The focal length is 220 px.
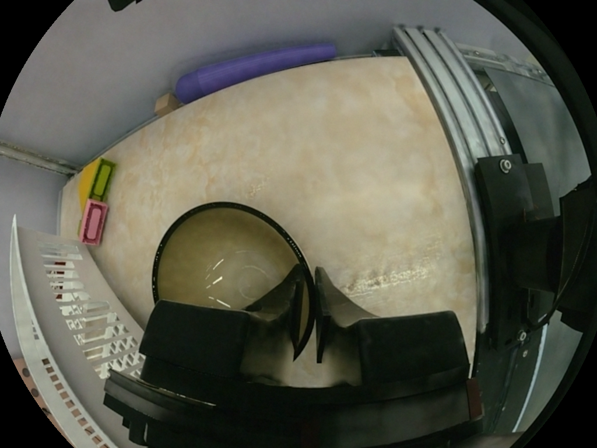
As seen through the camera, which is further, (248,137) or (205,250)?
(248,137)

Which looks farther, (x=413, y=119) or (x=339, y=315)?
(x=413, y=119)

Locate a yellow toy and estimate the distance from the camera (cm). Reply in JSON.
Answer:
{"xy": [84, 186], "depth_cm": 23.1}

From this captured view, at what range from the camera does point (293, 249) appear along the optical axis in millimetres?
122

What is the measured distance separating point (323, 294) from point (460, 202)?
0.568ft

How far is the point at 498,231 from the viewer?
0.463ft

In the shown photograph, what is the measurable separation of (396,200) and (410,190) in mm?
17

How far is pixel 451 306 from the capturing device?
16.2 centimetres

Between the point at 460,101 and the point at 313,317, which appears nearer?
the point at 313,317

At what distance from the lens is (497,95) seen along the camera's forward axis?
0.211 meters

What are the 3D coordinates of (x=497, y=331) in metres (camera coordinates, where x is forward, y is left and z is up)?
(0.133, -0.196, -0.105)

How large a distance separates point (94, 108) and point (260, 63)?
1.010 feet

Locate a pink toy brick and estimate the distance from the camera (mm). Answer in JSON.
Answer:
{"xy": [95, 227], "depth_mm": 223}

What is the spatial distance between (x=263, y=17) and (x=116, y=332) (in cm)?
46.7

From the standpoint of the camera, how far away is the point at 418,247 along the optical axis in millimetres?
174

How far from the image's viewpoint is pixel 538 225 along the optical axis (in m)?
0.099

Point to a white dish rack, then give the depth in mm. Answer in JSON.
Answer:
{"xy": [87, 288], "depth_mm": 173}

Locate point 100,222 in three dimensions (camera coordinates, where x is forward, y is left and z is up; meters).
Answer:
(0.237, 0.303, 0.002)

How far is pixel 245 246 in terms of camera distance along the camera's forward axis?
7.26 inches

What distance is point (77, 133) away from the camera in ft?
0.819
